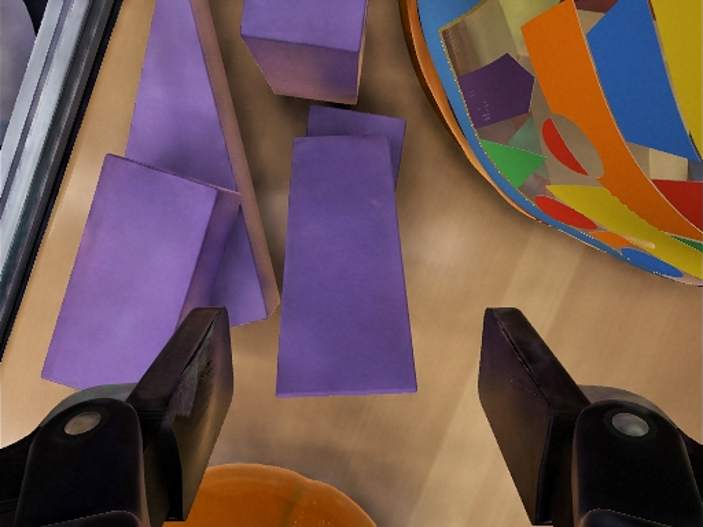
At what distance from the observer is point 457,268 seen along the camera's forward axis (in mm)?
243

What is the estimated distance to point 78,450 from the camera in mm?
60

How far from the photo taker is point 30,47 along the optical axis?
319mm

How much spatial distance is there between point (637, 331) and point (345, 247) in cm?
16.3

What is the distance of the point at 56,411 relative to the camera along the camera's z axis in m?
0.077

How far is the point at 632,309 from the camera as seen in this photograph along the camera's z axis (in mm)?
245

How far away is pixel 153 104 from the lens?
19.8 cm

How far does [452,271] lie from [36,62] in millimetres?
271

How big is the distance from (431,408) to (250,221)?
122 mm

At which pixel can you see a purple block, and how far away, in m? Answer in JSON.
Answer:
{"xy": [367, 354], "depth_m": 0.139}

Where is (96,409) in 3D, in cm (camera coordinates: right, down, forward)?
(-3.2, 1.9, 6.7)

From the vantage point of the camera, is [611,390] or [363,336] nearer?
[611,390]

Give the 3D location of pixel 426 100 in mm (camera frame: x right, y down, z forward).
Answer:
(34, -73, 236)

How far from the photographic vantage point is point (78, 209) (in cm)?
23.9

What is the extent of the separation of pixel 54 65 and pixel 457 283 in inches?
10.47

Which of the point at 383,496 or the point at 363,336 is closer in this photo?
the point at 363,336

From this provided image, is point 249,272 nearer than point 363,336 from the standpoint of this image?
No

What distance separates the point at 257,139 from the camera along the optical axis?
0.237 metres
